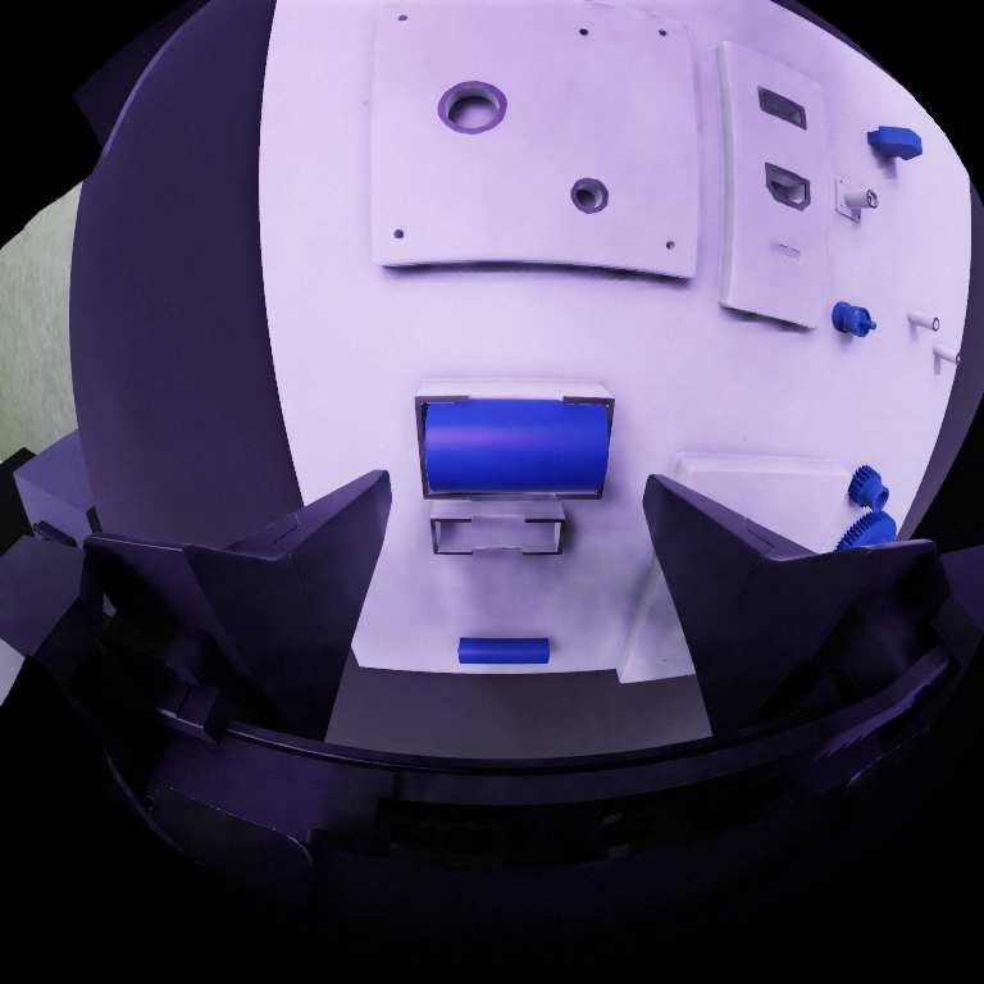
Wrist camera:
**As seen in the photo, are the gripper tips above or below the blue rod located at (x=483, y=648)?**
above

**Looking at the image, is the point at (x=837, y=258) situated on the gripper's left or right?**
right

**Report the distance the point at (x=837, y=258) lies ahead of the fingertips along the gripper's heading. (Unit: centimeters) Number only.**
4.6

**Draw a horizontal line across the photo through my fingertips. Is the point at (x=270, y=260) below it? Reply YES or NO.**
NO

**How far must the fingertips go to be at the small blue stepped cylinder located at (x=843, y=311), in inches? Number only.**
6.4

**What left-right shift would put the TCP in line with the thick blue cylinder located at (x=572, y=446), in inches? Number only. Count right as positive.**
0.7

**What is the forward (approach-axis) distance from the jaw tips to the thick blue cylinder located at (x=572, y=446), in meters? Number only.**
0.014

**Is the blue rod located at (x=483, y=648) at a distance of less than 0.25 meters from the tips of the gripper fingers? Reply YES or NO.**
YES

